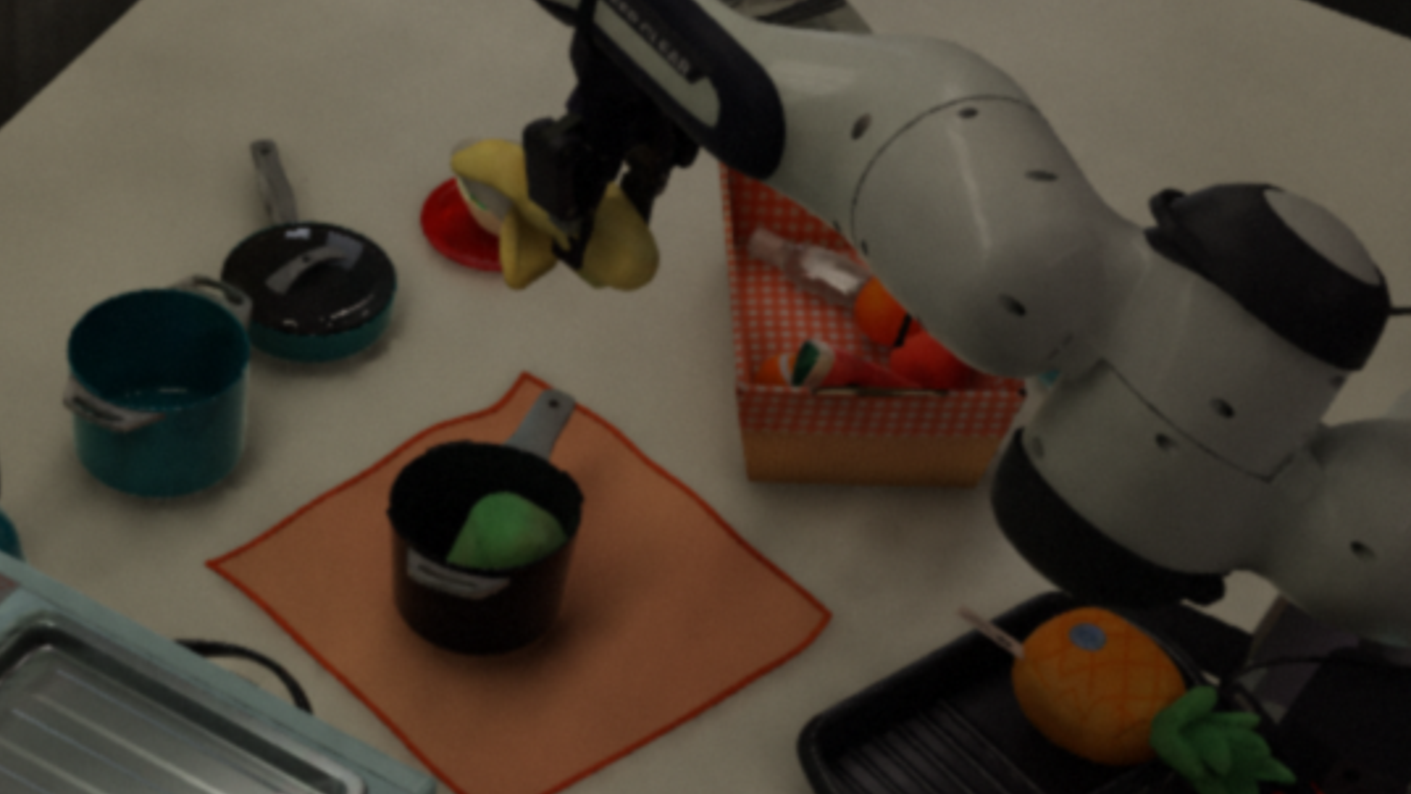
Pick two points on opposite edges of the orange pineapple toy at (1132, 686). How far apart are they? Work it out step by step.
Real size ~ 7.9 cm
Opposite edges: (1081, 757), (1161, 648)
Size in pixels = sqrt((1161 - 1081)**2 + (757 - 648)**2) = 135 px
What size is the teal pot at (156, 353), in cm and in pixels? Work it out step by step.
Real size ~ 13.5 cm
Opposite edges: (151, 498), (160, 289)
Size in pixels = sqrt((160 - 151)**2 + (498 - 289)**2) = 209 px
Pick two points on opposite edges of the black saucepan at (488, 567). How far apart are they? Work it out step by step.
Real size ~ 13.4 cm
Opposite edges: (480, 441), (494, 657)
Size in pixels = sqrt((494 - 480)**2 + (657 - 441)**2) = 216 px
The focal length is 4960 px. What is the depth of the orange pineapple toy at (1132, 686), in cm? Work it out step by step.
Depth = focal length * real size / size in pixels = 4960 * 7.9 / 135 = 290.3 cm
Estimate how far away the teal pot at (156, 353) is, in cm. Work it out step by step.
Depth = focal length * real size / size in pixels = 4960 * 13.5 / 209 = 320.4 cm
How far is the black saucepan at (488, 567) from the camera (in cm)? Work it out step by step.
Depth = focal length * real size / size in pixels = 4960 * 13.4 / 216 = 307.7 cm
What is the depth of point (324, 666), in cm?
297.7
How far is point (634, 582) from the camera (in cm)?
304.5
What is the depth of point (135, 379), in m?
3.151
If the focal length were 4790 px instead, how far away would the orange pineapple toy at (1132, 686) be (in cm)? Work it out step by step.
Depth = focal length * real size / size in pixels = 4790 * 7.9 / 135 = 280.3 cm
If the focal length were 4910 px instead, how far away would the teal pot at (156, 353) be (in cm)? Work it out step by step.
Depth = focal length * real size / size in pixels = 4910 * 13.5 / 209 = 317.2 cm
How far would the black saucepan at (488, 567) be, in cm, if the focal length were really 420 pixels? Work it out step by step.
Depth = focal length * real size / size in pixels = 420 * 13.4 / 216 = 26.1 cm
